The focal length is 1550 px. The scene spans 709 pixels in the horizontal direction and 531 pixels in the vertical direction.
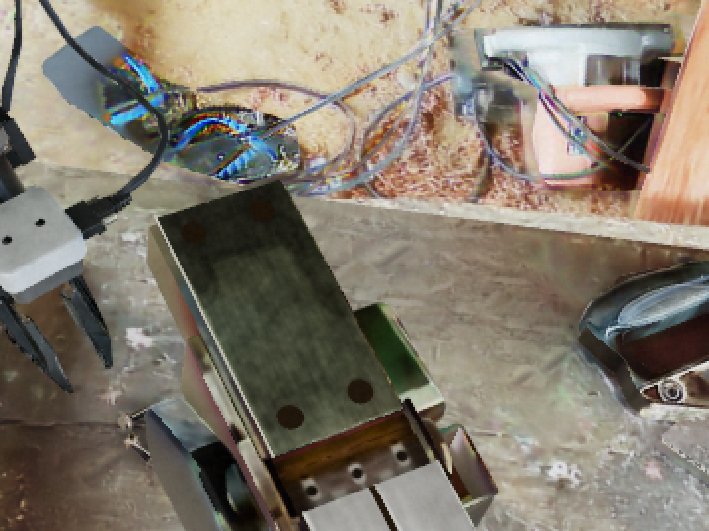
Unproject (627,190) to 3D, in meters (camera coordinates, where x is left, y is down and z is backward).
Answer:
(-0.364, -0.100, -2.086)

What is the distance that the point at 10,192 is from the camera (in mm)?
857

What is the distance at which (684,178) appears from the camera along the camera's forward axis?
203.0 centimetres

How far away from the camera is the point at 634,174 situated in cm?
207.6

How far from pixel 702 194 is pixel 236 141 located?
613 mm

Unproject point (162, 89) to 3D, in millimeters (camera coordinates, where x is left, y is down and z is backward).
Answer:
(246, -225, -1991)

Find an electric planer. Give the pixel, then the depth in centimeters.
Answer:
(316, 385), 79.9 centimeters

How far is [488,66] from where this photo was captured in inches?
80.27

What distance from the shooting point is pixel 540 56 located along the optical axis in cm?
204.3

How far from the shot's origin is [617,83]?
2.05m

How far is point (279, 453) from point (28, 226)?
181 millimetres

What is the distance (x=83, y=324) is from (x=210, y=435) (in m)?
0.13

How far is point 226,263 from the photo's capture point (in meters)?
0.83

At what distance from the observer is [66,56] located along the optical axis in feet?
6.55
